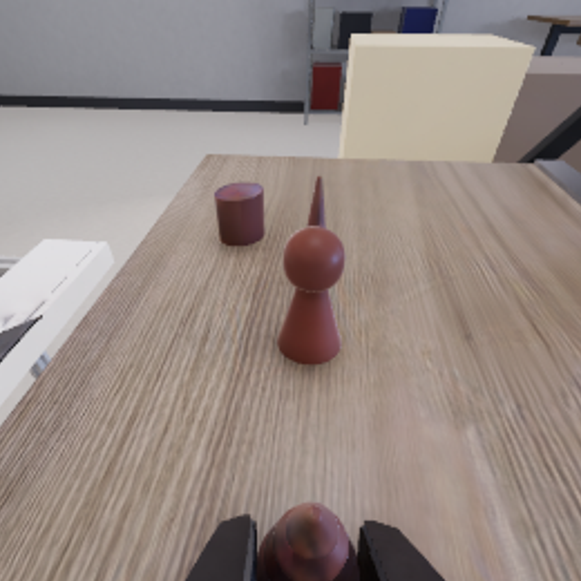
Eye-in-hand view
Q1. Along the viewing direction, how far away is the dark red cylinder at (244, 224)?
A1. 0.306 metres

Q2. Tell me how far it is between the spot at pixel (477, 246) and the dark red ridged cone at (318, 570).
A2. 0.299 metres

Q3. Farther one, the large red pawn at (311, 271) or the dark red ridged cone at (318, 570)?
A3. The large red pawn

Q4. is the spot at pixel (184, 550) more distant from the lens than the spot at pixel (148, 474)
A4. No

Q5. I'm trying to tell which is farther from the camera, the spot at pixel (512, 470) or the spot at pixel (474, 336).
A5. The spot at pixel (474, 336)

